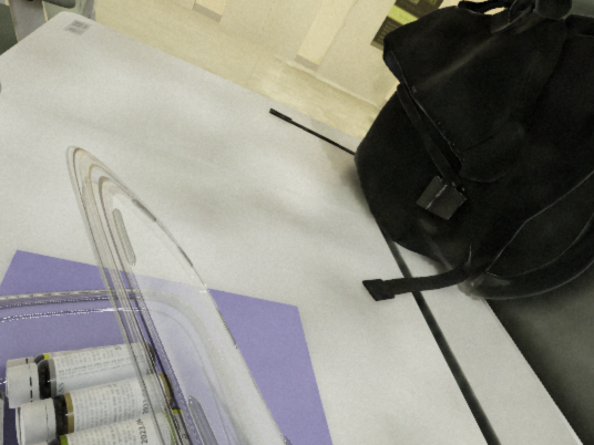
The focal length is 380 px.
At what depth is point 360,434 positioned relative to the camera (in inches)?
12.23

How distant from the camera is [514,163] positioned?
515 mm

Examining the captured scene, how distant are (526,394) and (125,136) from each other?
23.42 inches

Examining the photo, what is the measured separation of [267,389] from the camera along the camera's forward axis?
29.4 cm

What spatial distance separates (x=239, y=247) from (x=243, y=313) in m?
0.096

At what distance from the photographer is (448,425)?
37.2 cm

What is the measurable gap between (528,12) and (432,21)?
0.651 feet

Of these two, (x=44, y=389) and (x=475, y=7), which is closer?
(x=44, y=389)

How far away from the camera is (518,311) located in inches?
24.02

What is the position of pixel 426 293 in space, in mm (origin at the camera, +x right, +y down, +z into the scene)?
(177, 103, 548)

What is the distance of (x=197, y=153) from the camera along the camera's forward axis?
52.9 centimetres

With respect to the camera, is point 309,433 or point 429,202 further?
point 429,202

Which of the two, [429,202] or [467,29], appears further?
[467,29]

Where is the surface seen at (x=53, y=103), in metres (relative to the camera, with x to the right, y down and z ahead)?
(-0.304, -0.148, 0.446)

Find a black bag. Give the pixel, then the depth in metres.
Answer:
(514,151), 0.512 metres

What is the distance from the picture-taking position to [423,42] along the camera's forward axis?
67.3cm

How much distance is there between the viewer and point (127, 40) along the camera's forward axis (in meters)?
0.724

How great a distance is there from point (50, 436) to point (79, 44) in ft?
2.104
